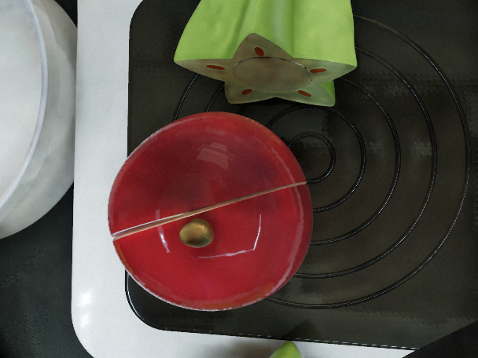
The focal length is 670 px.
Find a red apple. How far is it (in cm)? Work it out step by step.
Position in the image: (196, 274)
Edge pixels: (137, 282), (312, 233)
Size in the image = sqrt((312 - 137)**2 + (282 - 233)**2) = 182 px
True size ~ 4.6 cm
Depth = focal length * true size / size in the image = 670 * 4.6 / 182 = 16.9 cm
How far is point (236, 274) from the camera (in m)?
0.162
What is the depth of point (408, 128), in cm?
20.0
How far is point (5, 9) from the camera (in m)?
0.278
